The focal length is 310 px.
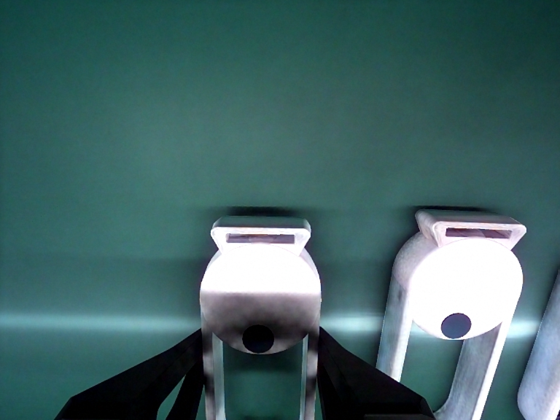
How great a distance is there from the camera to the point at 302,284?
0.131 meters

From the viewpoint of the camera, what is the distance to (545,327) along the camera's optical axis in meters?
0.167

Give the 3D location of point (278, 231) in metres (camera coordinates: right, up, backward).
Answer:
(-0.001, -0.009, -0.126)

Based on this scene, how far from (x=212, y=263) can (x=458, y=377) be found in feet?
0.511

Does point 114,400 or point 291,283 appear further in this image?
point 291,283

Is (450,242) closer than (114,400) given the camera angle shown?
No

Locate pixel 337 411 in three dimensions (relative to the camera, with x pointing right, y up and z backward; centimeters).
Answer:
(2.4, -8.3, -12.8)

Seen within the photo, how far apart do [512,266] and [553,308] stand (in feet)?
0.180

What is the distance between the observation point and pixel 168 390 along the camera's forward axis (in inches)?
4.14

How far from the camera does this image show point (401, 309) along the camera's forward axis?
0.146 metres

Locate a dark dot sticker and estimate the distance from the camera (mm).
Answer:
(456, 326), 145 mm

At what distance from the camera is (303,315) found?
134 mm

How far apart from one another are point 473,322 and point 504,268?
2.9cm

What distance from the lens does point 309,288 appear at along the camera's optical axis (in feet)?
0.431

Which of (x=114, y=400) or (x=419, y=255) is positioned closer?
(x=114, y=400)

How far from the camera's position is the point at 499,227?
0.435 feet

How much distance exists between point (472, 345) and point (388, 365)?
0.158 feet

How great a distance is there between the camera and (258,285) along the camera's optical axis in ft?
0.430
